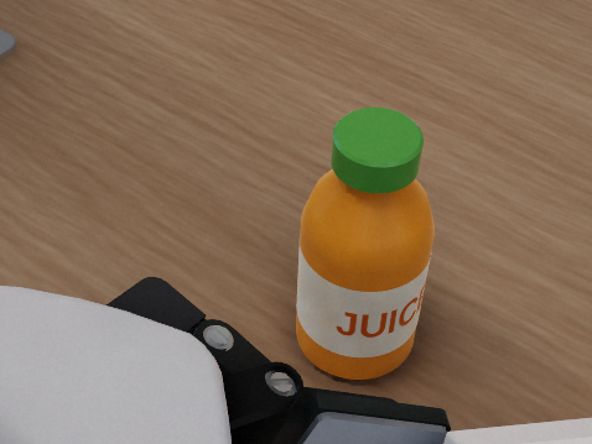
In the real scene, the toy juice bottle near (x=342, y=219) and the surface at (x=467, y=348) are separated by 3.5 inches, point to point.
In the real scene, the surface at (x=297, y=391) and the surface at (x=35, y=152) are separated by 8.1 inches, point to point.
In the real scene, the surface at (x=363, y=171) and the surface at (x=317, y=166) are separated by 5.4 inches, point to point.
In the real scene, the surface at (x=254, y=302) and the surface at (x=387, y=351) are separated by 2.3 inches, point to point.
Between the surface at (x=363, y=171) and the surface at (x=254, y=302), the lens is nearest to the surface at (x=363, y=171).
